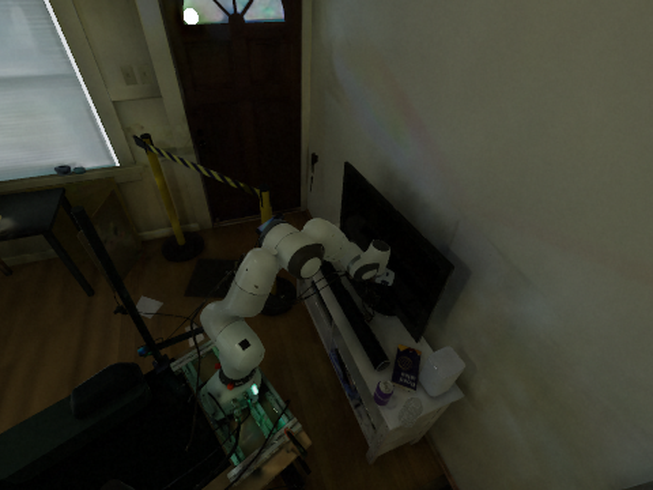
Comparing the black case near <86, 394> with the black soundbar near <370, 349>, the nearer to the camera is the black case.
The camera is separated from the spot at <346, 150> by 2.10 meters.
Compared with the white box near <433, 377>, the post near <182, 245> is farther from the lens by 1.43 meters.
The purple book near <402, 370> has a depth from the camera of 1.41 meters.
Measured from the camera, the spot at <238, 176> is 2.76 meters away.
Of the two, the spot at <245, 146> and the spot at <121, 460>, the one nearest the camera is the spot at <121, 460>.
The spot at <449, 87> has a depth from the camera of 1.17 meters.
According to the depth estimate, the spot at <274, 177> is 2.90 meters from the camera.
